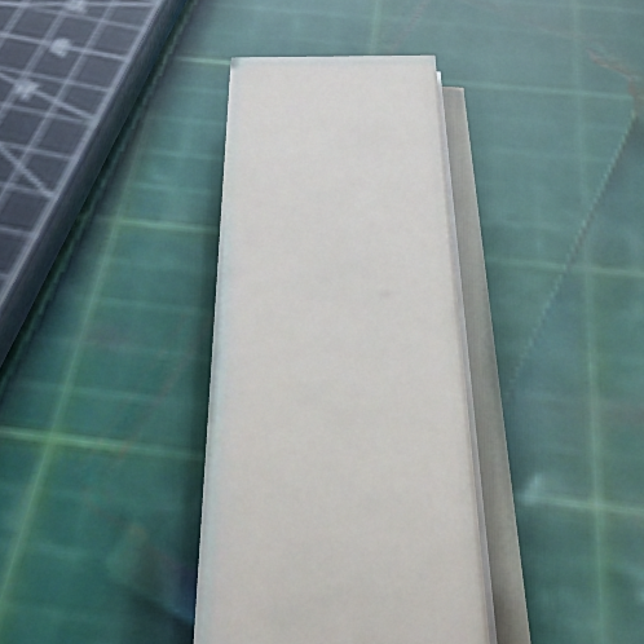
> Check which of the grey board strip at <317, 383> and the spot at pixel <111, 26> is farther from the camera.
The spot at pixel <111, 26>.
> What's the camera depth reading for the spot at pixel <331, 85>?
163 millimeters.
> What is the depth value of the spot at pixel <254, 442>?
126 millimeters.
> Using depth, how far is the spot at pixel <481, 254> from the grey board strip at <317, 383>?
44 millimeters.
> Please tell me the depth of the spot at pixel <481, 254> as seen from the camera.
152 millimeters.
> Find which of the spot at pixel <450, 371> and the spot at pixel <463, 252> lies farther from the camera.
The spot at pixel <463, 252>.
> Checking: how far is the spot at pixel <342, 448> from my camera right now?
125 millimeters.
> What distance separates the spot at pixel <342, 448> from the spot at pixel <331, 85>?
77 millimeters.
